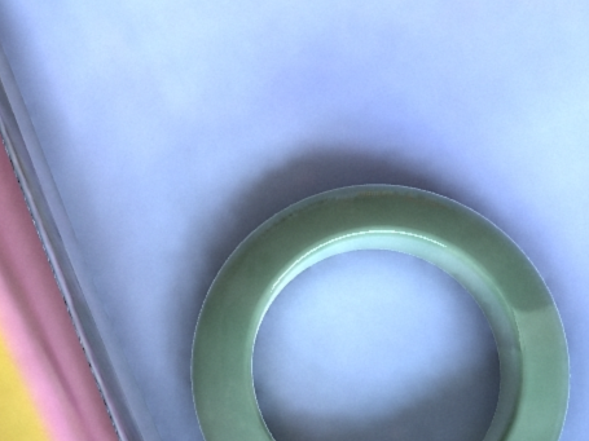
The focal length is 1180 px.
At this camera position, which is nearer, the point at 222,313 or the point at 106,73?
the point at 222,313

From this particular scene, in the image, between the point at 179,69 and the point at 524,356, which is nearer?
the point at 524,356

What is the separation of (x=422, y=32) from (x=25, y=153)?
10.1 centimetres

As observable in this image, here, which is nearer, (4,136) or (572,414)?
(4,136)

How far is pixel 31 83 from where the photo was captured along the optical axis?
0.932 ft

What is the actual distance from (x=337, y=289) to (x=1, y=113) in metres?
0.086

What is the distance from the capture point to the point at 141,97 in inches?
11.21

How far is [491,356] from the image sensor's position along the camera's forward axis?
27.7 cm

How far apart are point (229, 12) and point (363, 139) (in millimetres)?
45

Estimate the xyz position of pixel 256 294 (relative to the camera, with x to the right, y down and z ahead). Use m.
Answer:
(-0.008, 0.016, 0.257)

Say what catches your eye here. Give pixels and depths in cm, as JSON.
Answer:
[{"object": "green jade bangle", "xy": [271, 265], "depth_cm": 25.9}]

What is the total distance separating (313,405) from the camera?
27.2 cm

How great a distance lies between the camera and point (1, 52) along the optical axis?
281mm

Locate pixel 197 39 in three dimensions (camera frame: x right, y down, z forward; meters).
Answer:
(-0.024, -0.044, 0.288)

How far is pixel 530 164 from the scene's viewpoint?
28.6 centimetres

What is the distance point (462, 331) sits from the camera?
0.277 metres

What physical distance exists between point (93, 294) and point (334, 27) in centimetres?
8.7

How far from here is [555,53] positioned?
0.958 feet
